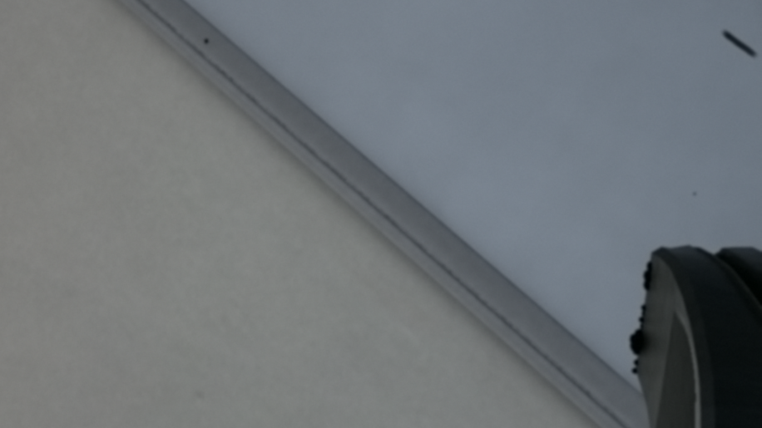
The spot at x=641, y=125 — how far ahead of the fingertips along the approach axis? Answer in centimetres. Roughly is fine. Answer in a sentence. The forward distance from the fingertips along the approach axis to the spot at x=641, y=125 is 16 centimeters.
The spot at x=40, y=164 — how far ahead of the fingertips along the approach axis? Answer in centimetres. Roughly is fine. Answer in a sentence. The forward distance from the fingertips along the approach axis to the spot at x=40, y=164 is 25 centimeters.
The spot at x=371, y=417 — how far ahead of the fingertips along the approach axis? Answer in centimetres. Roughly is fine. Answer in a sentence. The forward distance from the fingertips along the approach axis to the spot at x=371, y=417 is 16 centimeters.
Which way must you shift to be aligned with the spot at x=40, y=164: left or right? Answer in a sentence. The spot at x=40, y=164 is positioned to the gripper's left.
Is the gripper more to the left than the spot at x=371, y=417 is? (yes/no) No.
How should the TCP move vertically in its camera image, up or down, to point straight at the spot at x=371, y=417? Answer in a sentence. Per the wrist feed, pointing the jaws at the spot at x=371, y=417 needs a move down.
